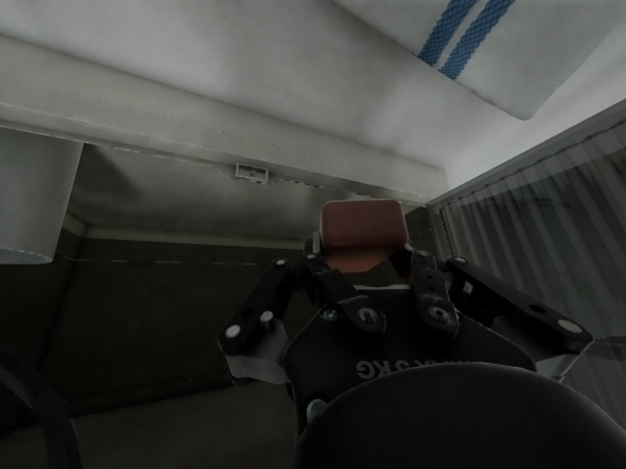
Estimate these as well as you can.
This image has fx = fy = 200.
- Which one is more in the foreground, the reddish-brown box located at (349, 228) or the point at (206, 354)?
= reddish-brown box located at (349, 228)
- Which one is more in the foreground, the point at (38, 418) or the point at (489, 0)?
= point at (38, 418)
- Which one is more in the foreground, the point at (257, 87) or the point at (233, 432)?
= point at (257, 87)
- Judging from the image, how far is the reddish-brown box located at (349, 228) from the point at (233, 432), in inches? Just the number.
= 9.5
- What's the depth to the point at (155, 47), in inches? Just the number.
= 4.6
- Estimate the distance that separates the point at (206, 354) and the point at (257, 87). (Unit: inches) Just the number.
= 14.8
